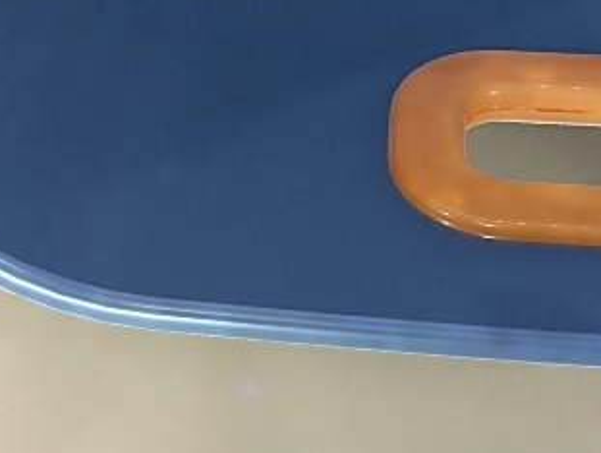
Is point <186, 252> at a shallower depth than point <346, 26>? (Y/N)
Y
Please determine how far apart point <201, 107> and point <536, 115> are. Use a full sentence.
A string stretched from point <201, 107> to point <536, 115> would measure 40 mm.
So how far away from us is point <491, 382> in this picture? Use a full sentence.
From where the picture was taken, point <491, 382> is about 273 mm away.
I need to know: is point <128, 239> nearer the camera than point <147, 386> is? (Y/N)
Y
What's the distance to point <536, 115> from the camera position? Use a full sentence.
In camera coordinates, point <536, 115> has a depth of 177 mm.
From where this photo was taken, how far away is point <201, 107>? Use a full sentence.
The depth of point <201, 107> is 173 mm.
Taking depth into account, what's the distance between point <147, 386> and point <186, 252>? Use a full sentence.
Point <147, 386> and point <186, 252> sit about 131 mm from each other.
